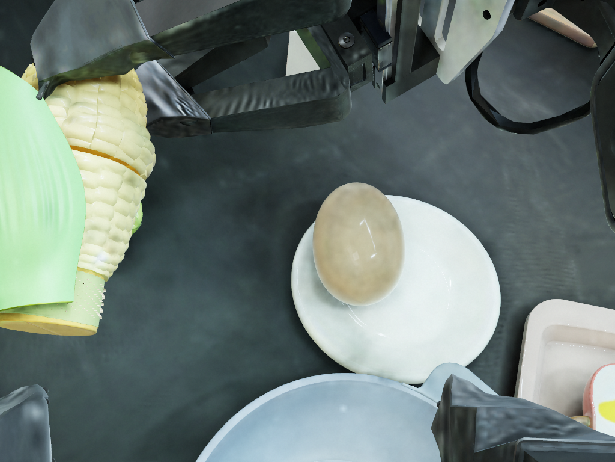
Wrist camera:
How far back from point 344,337 is point 490,151 along the optical axis? No need to be exact. Tell me briefly. 3 inches farther.
which of point 296,84 and point 545,232 does the camera see from farther away
Answer in a sentence. Point 545,232, it's more distant.
Distance between point 38,378 and point 490,151 please
No need to be exact. Tell me briefly. About 10 inches.
Has point 133,284 got more than 25 inches of space between it and the camera? no
I want to know how far point 344,337 is from point 296,84. No need to be exact. Answer in a sentence. I'd say 5 inches.
